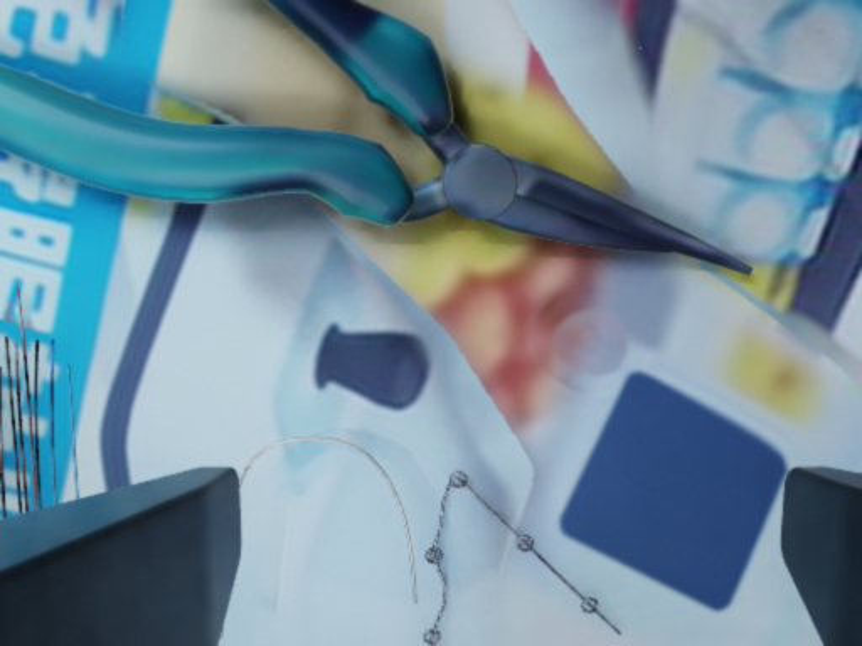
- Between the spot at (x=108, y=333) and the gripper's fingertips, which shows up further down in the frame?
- the gripper's fingertips
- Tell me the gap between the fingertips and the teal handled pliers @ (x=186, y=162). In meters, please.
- 0.101 m
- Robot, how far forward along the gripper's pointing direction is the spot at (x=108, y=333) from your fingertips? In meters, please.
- 0.093 m
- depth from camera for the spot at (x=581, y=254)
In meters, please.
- 0.191 m
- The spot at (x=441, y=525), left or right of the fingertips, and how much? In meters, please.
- left by 0.006 m
